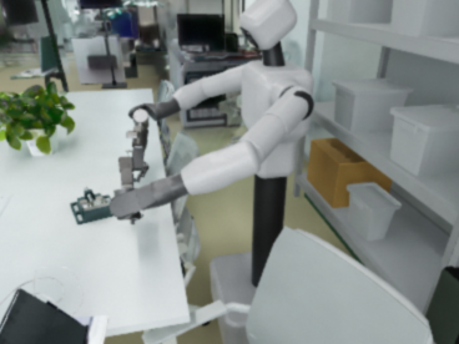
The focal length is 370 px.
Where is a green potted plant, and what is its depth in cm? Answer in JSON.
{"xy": [18, 124], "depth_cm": 158.7}
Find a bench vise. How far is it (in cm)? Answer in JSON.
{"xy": [96, 212], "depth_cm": 124.1}
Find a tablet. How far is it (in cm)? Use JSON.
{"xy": [28, 340], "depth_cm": 58.9}
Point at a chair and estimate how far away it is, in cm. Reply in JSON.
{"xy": [326, 327], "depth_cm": 85.5}
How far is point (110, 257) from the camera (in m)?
1.082
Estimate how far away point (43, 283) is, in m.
0.983
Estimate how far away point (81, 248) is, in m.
1.117
